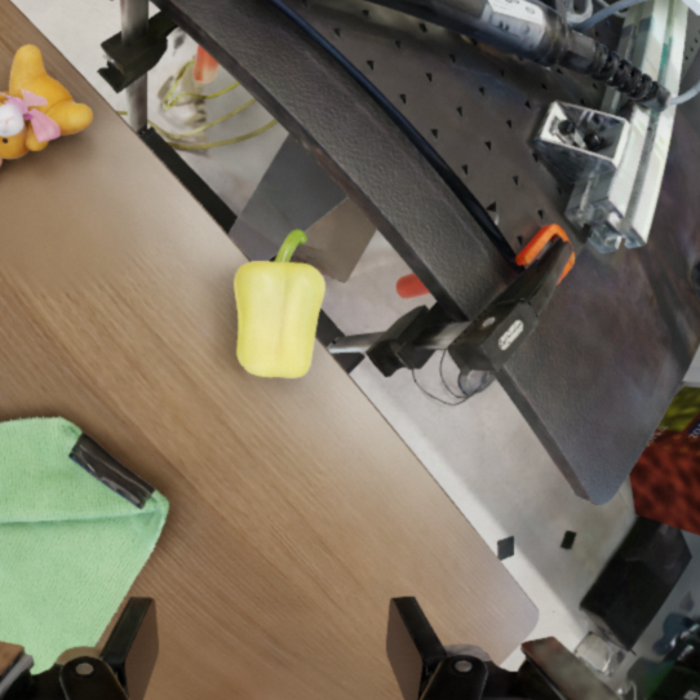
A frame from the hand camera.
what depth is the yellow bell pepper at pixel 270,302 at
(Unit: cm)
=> 23.5cm.
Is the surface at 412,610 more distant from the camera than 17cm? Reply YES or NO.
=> NO.
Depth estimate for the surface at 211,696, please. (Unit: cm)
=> 26.6cm.
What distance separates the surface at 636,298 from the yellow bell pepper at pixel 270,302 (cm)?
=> 26.5cm.
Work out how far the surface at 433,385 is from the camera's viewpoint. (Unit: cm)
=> 112.7cm.
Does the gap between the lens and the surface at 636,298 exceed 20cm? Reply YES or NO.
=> YES.
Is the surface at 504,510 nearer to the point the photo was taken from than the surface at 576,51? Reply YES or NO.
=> NO.
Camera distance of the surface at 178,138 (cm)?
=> 92.2cm.
